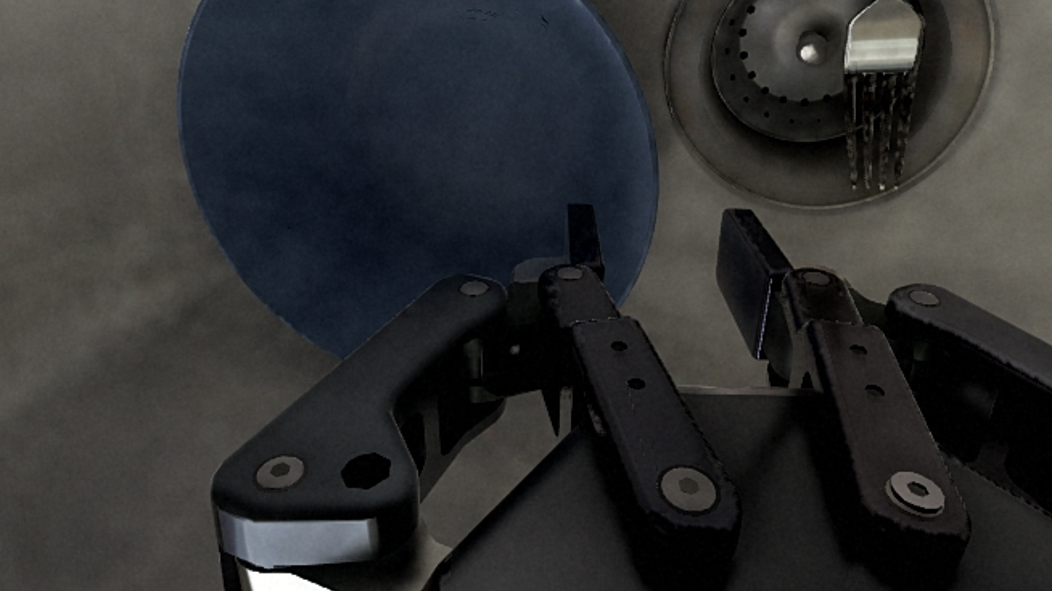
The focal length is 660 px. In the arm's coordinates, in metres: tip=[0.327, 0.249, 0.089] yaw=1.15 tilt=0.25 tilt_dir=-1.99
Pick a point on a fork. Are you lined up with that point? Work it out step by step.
Fork: pixel (896, 23)
Where the gripper would land: (682, 131)
Gap right in the picture ≈ 0.072 m
Gap up in the picture ≈ 0.048 m
Picture right, in the arm's axes = (cos(yaw), sin(yaw)) = (cos(1.15), sin(1.15)) = (0.408, 0.913)
Picture up, in the arm's axes = (-sin(yaw), cos(yaw)) = (-0.913, 0.408)
Move = gap right · picture right + gap up · picture up = 0.072 · (0.408, 0.913) + 0.048 · (-0.913, 0.408) = (-0.014, 0.085) m
Target = tip + move = (0.327, 0.249) + (-0.014, 0.085) = (0.313, 0.334) m
Distance to move = √((-0.014)² + 0.085²) = 0.086 m
Lined up (within 0.02 m)? 0.086 ≥ 0.02, so no
